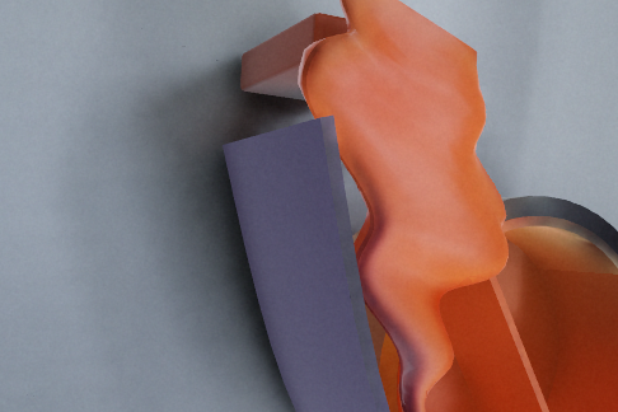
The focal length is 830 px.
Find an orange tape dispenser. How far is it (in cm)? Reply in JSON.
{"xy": [384, 349], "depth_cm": 19.3}
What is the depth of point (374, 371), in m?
0.178
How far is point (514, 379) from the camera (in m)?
0.220
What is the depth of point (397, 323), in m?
0.182
